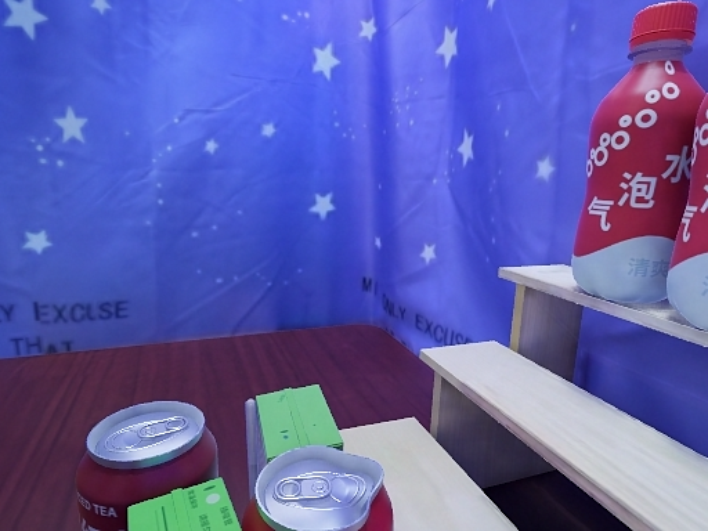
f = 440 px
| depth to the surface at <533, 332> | 340 millimetres |
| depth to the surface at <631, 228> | 240 millimetres |
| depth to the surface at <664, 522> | 172 millimetres |
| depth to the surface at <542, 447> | 221 millimetres |
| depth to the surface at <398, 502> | 256 millimetres |
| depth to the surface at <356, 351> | 623 millimetres |
